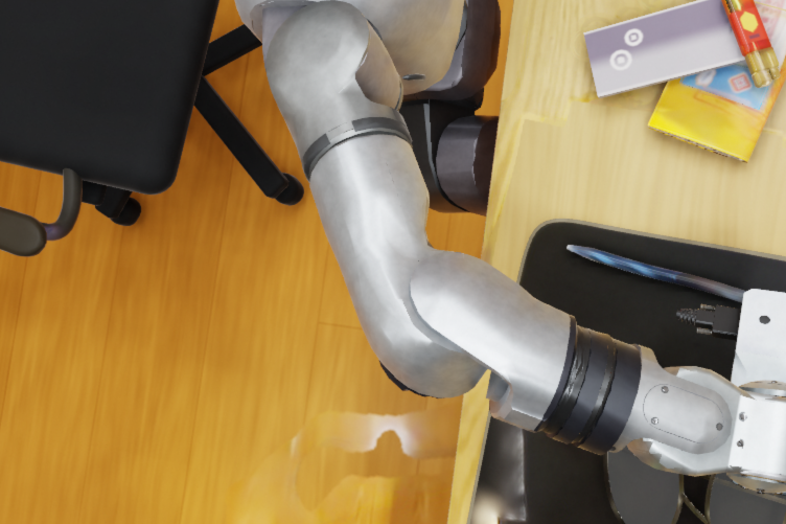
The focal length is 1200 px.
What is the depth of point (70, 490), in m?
2.030
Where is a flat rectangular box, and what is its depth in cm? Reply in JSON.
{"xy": [694, 44], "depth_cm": 92.9}
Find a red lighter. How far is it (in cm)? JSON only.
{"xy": [742, 0], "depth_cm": 90.9}
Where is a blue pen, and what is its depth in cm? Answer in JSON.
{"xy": [680, 278], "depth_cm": 91.9}
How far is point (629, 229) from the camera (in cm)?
95.2
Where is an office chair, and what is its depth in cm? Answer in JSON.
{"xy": [26, 39], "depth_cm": 160.2}
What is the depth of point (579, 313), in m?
0.957
